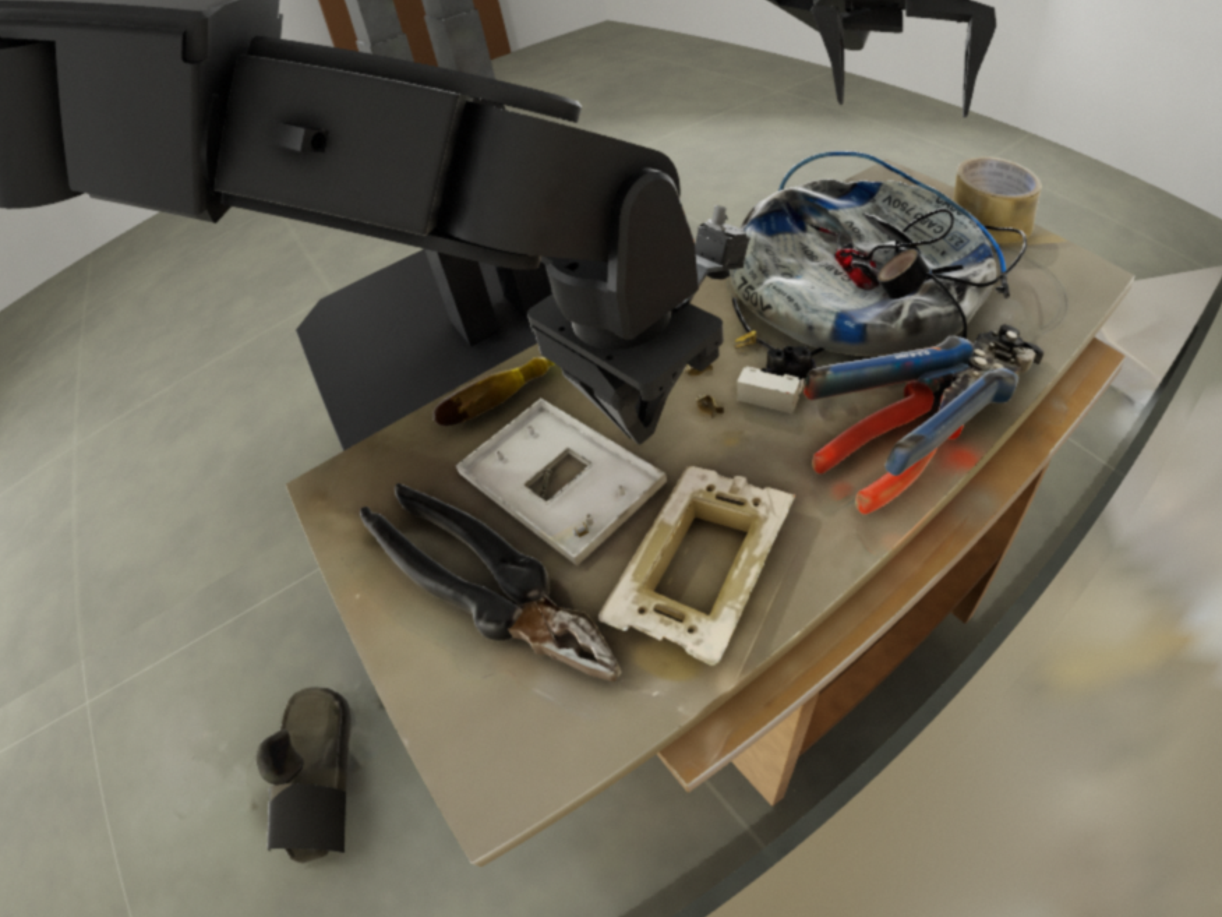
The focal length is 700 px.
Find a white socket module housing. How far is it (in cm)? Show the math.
Position in the image: (759, 390)
Edges: (736, 381), (799, 396)
Size in the image = √((799 - 736)² + (396 - 381)²) = 65 px
Actual size ≈ 4.7 cm
Depth = focal length × actual size / size in the image = 700 × 4.7 / 65 = 50.6 cm
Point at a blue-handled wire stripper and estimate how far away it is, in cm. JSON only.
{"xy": [966, 364], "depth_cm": 44.4}
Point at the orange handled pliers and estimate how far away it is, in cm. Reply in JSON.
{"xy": [893, 413], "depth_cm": 43.5}
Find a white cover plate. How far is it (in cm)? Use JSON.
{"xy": [511, 448], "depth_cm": 50.4}
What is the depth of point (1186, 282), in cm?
113.9
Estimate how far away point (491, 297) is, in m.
1.10
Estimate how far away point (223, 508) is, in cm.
121.5
